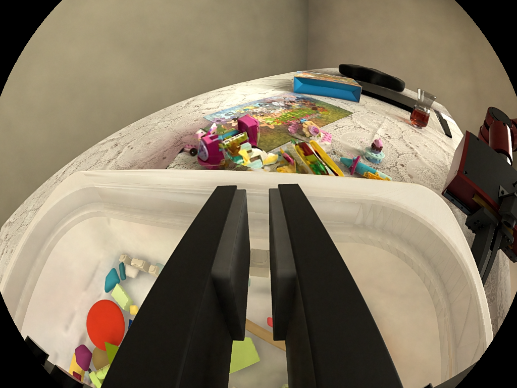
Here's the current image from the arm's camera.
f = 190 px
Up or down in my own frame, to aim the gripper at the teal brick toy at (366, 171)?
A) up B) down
B)
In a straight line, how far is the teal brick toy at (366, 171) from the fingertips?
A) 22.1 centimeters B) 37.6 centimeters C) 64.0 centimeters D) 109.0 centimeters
A)
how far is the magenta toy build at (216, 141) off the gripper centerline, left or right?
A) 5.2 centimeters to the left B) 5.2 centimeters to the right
A)
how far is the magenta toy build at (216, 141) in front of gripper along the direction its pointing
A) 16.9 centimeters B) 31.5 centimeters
A)
